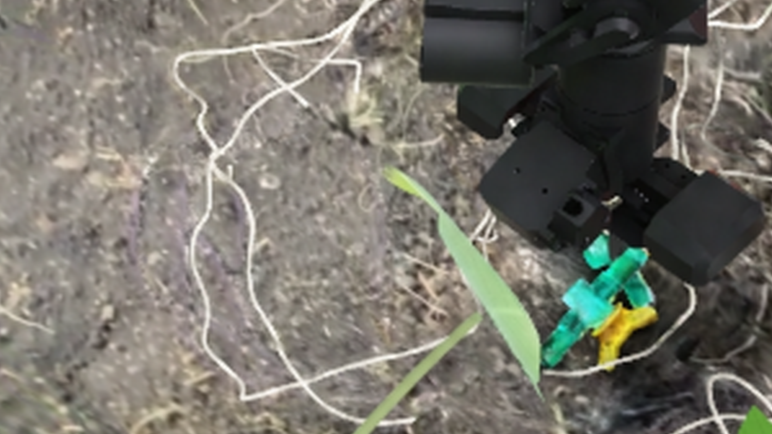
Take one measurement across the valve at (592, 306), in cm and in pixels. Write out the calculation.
Actual size ≈ 4.9 cm
Edges: (573, 286), (623, 340)
Apparent size = √((623 - 573)² + (340 - 286)²) = 74 px
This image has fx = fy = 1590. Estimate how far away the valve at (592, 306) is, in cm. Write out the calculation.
Distance = focal length × actual size / apparent size = 1590 × 4.9 / 74 = 105.3 cm
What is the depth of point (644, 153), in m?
0.897
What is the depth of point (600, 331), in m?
1.048
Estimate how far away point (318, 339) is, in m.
1.110
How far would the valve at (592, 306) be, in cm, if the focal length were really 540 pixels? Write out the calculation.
Distance = focal length × actual size / apparent size = 540 × 4.9 / 74 = 35.8 cm
